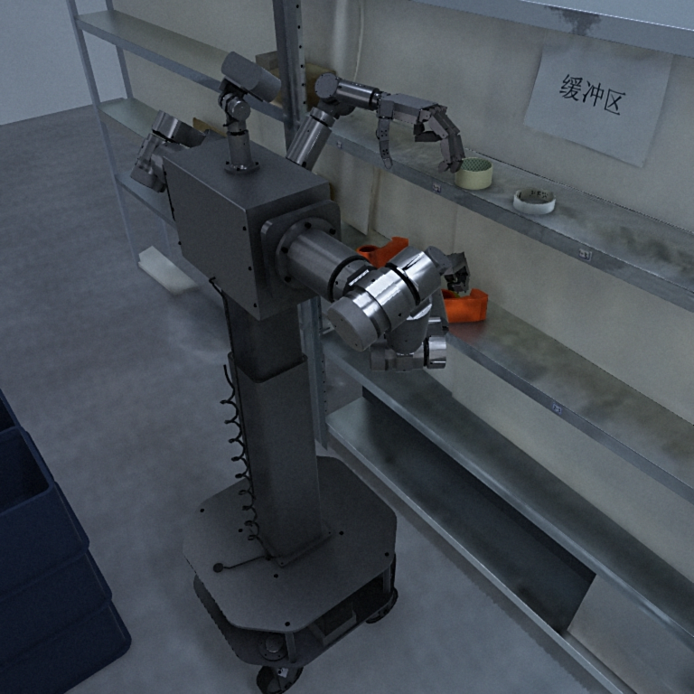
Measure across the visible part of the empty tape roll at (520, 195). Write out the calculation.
Actual span ≈ 8.3 cm
Opposite edges: (514, 198), (554, 203)
Span in pixels = √((554 - 514)² + (203 - 198)²) = 40 px
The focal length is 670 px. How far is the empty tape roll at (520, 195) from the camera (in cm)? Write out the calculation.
Depth = focal length × actual span / span in pixels = 670 × 8.3 / 40 = 139.0 cm
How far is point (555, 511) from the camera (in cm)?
176.5
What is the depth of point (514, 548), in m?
2.14
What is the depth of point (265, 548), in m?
1.82
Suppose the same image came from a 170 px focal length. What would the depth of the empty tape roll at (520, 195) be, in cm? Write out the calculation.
Depth = focal length × actual span / span in pixels = 170 × 8.3 / 40 = 35.3 cm
